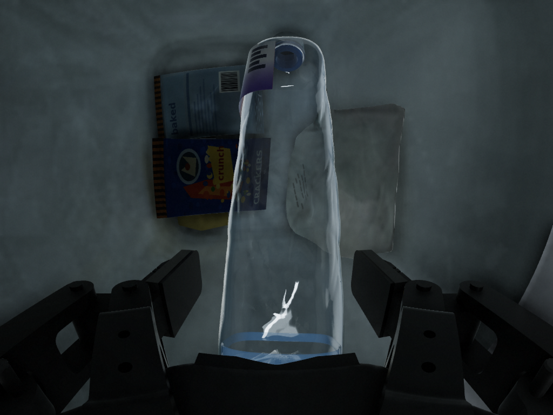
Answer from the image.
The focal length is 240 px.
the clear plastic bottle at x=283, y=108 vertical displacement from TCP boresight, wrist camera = up 7.9 cm
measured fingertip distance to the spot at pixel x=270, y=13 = 17.1 cm
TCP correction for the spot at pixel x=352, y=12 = right 4.8 cm, then up 14.9 cm
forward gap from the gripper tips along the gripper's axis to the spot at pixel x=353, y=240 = 4.7 cm
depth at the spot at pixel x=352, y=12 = 11.0 cm
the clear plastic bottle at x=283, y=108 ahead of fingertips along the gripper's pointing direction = 3.0 cm
